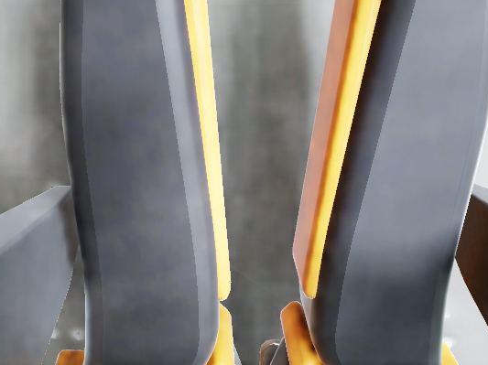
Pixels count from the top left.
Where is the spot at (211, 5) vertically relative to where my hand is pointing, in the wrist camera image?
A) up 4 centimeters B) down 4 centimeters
A) up 4 centimeters
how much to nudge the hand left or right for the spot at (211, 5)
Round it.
left 1 centimeter
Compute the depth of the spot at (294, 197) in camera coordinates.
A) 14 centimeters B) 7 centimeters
A) 14 centimeters
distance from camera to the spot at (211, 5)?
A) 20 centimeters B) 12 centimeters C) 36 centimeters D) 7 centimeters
B) 12 centimeters
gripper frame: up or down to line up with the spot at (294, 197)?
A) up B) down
B) down
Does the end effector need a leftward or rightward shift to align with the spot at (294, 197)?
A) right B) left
A) right
